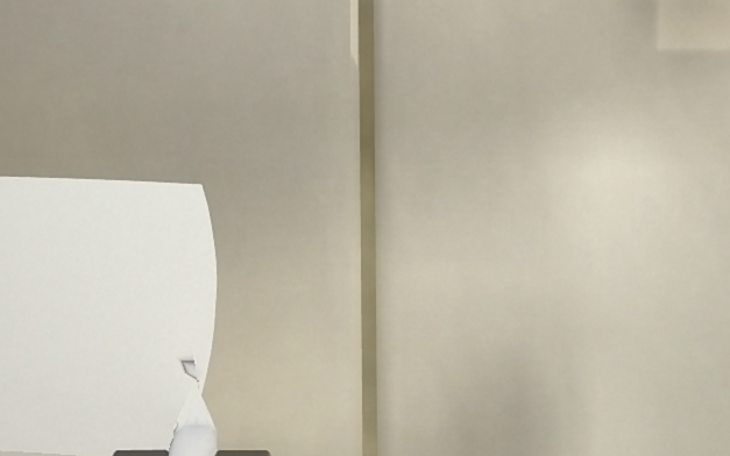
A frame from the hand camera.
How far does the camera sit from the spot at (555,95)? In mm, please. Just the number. 256
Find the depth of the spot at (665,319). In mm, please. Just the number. 260
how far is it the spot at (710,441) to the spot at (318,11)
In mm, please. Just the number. 107
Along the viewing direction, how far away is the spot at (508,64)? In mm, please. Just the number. 255
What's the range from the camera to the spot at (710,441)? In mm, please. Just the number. 262
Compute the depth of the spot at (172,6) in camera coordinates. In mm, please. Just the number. 250
